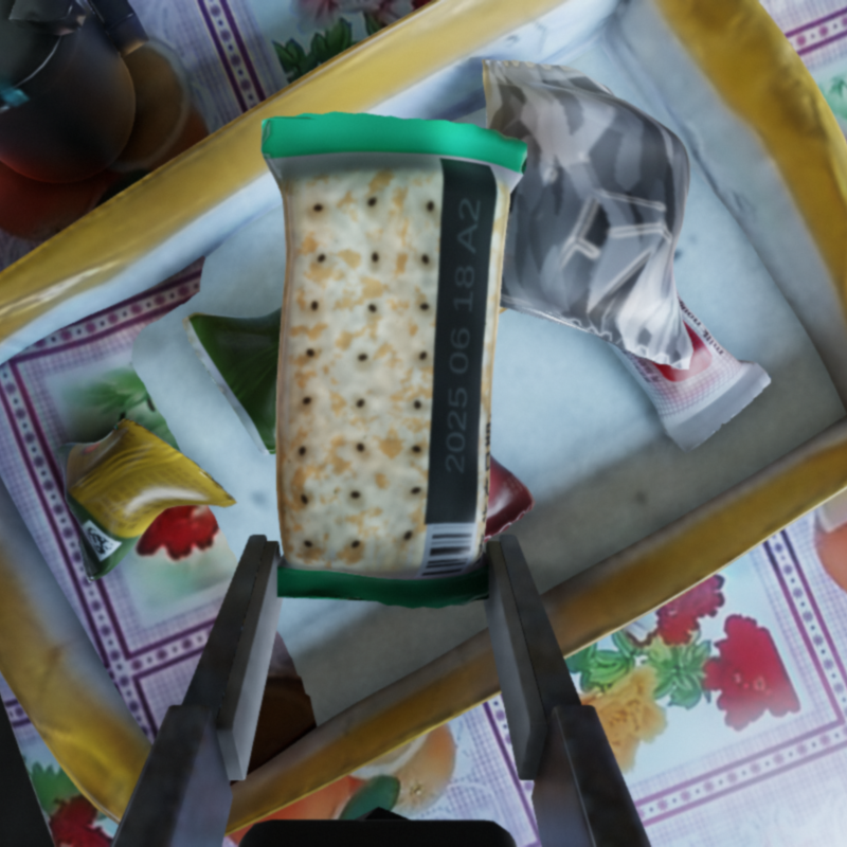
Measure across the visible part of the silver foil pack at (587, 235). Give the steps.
Real size ≈ 9.0 cm
Endpoints: (585, 74), (589, 333)
Size in pixels = √((589 − 585)² + (333 − 74)²) = 259 px
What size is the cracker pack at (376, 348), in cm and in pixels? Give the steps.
Real size ≈ 11.2 cm
Endpoints: (356, 600), (396, 117)
Size in pixels = √((396 − 356)² + (600 − 117)²) = 485 px
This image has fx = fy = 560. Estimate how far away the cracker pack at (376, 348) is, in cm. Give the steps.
Distance from the camera = focal length × real size / size in pixels = 560 × 11.2 / 485 = 12.9 cm
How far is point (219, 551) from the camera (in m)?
0.21
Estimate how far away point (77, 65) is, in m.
0.17
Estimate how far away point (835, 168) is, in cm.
17.8
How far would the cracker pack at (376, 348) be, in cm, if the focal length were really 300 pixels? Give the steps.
Distance from the camera = focal length × real size / size in pixels = 300 × 11.2 / 485 = 6.9 cm
